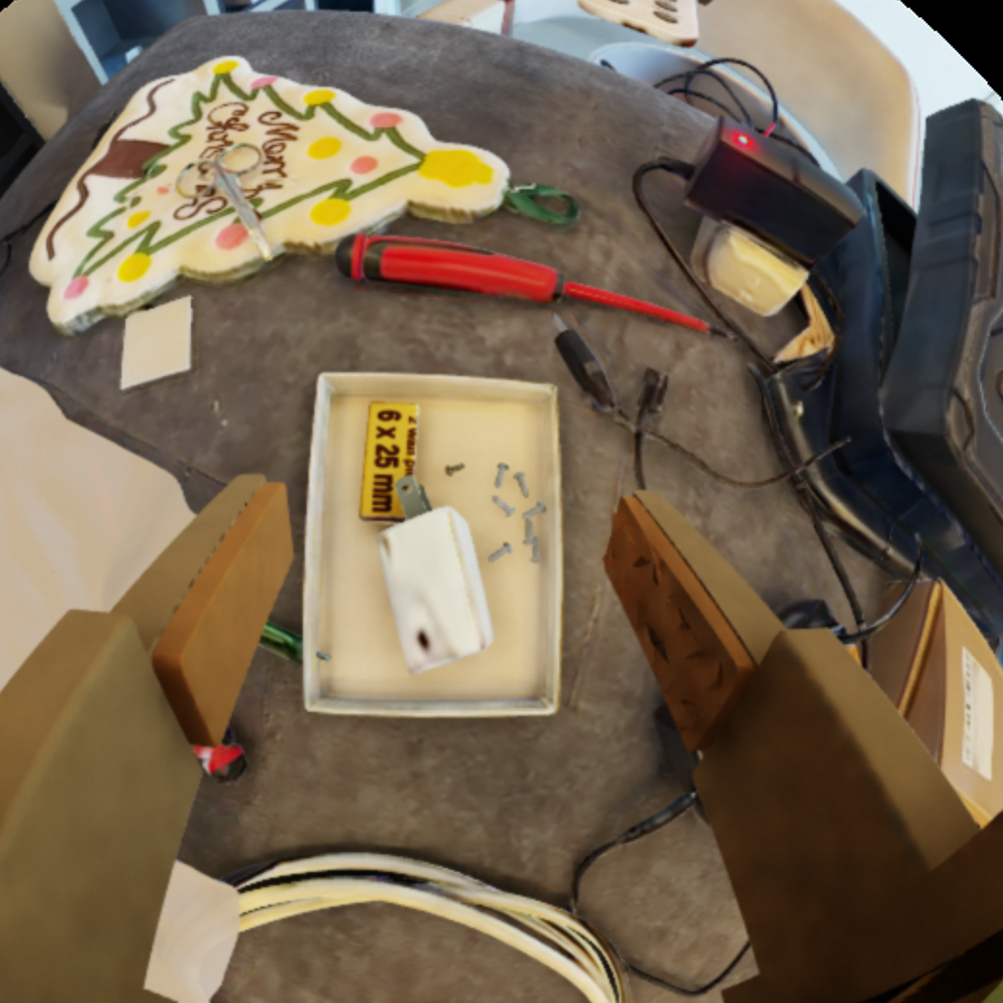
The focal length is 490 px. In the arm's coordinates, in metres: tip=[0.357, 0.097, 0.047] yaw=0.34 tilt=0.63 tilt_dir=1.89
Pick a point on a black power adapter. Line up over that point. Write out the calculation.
Black power adapter: at (751, 174)
Going straight down, the gripper lands at: (433, 554)
Gap right in the picture ≈ 0.110 m
Gap up in the picture ≈ 0.145 m
Picture right, in the arm's axes = (cos(yaw), sin(yaw)) = (cos(0.34), sin(0.34)) = (0.943, 0.333)
Picture up, in the arm's axes = (-sin(yaw), cos(yaw)) = (-0.333, 0.943)
Move = gap right × picture right + gap up × picture up = 0.110 × (0.943, 0.333) + 0.145 × (-0.333, 0.943) = (0.055, 0.173) m
Goal = tip + move = (0.357, 0.097) + (0.055, 0.173) = (0.412, 0.270) m
Distance to move = √(0.055² + 0.173²) = 0.182 m
Lined up to begin with (within 0.02 m)? 0.182 ≥ 0.02, so no
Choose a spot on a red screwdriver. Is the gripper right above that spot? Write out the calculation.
Red screwdriver: at (531, 276)
Going straight down, the gripper lands at: (433, 554)
Gap right in the picture ≈ 0.033 m
Gap up in the picture ≈ 0.108 m
Picture right, in the arm's axes = (cos(yaw), sin(yaw)) = (cos(0.34), sin(0.34)) = (0.943, 0.333)
Picture up, in the arm's axes = (-sin(yaw), cos(yaw)) = (-0.333, 0.943)
Move = gap right × picture right + gap up × picture up = 0.033 × (0.943, 0.333) + 0.108 × (-0.333, 0.943) = (-0.005, 0.113) m
Goal = tip + move = (0.357, 0.097) + (-0.005, 0.113) = (0.352, 0.210) m
Distance to move = √((-0.005)² + 0.113²) = 0.113 m
Lined up (within 0.02 m)? 0.113 ≥ 0.02, so no
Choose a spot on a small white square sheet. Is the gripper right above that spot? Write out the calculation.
Small white square sheet: at (145, 344)
Going straight down, the gripper lands at: (433, 554)
Gap right in the picture ≈ -0.121 m
Gap up in the picture ≈ 0.085 m
Picture right, in the arm's axes = (cos(yaw), sin(yaw)) = (cos(0.34), sin(0.34)) = (0.943, 0.333)
Picture up, in the arm's axes = (-sin(yaw), cos(yaw)) = (-0.333, 0.943)
Move = gap right × picture right + gap up × picture up = -0.121 × (0.943, 0.333) + 0.085 × (-0.333, 0.943) = (-0.142, 0.040) m
Goal = tip + move = (0.357, 0.097) + (-0.142, 0.040) = (0.215, 0.137) m
Distance to move = √((-0.142)² + 0.040²) = 0.148 m
Lined up (within 0.02 m)? 0.148 ≥ 0.02, so no
